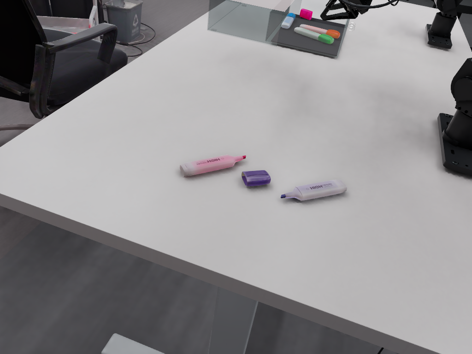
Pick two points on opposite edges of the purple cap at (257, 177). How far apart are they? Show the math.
Physical span: about 4.2 cm
Edges: (242, 179), (270, 177)
Apparent span = sqrt((270 - 242)^2 + (179 - 177)^2) = 28 px
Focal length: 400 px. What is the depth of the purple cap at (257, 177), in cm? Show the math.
Depth = focal length * physical span / apparent span = 400 * 4.2 / 28 = 60.0 cm
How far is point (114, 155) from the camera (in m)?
0.613
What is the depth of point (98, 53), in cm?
150.5
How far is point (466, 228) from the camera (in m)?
0.577
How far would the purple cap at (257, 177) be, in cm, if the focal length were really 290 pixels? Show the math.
Depth = focal length * physical span / apparent span = 290 * 4.2 / 28 = 43.5 cm
